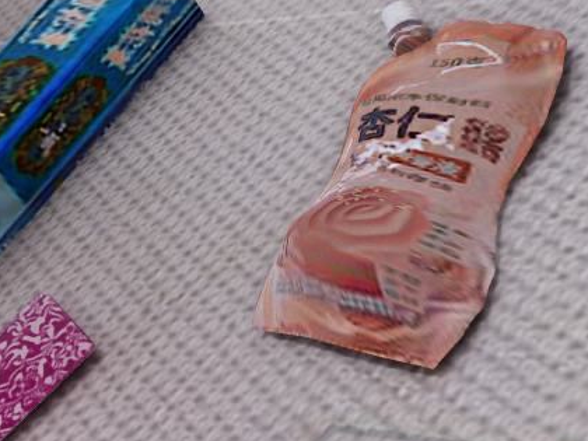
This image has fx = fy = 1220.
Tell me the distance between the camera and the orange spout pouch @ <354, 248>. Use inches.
about 20.8in
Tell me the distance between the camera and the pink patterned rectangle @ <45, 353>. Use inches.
about 23.6in
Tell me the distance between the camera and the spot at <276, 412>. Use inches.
about 21.0in
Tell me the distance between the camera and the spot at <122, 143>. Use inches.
about 26.7in
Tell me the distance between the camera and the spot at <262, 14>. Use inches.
about 27.4in
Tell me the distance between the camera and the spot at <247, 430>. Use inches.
about 21.0in
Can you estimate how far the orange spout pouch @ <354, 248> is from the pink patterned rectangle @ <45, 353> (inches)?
about 6.8in
